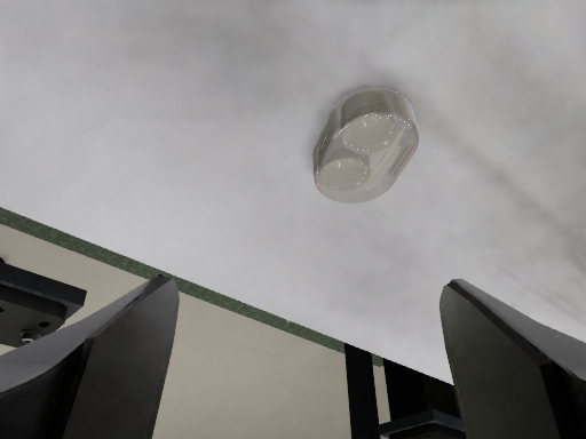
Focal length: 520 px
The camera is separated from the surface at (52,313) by 13.6 inches.
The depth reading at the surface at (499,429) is 4.1 inches.
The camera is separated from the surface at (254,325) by 74.6 inches.
